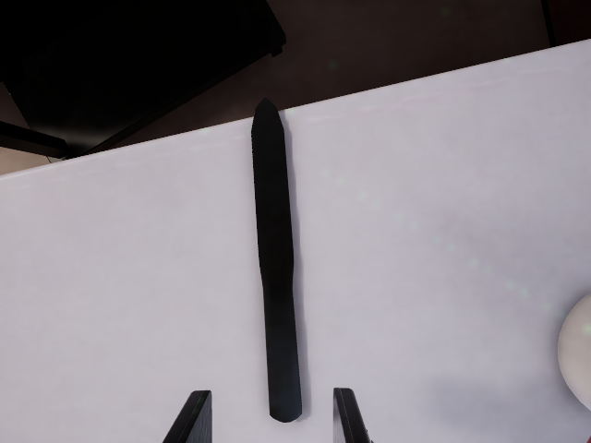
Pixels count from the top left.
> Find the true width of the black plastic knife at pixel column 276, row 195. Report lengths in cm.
The width across the black plastic knife at pixel column 276, row 195 works out to 1.6 centimeters.
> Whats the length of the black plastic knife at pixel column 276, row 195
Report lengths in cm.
The overall length of the black plastic knife at pixel column 276, row 195 works out to 15.6 centimeters.
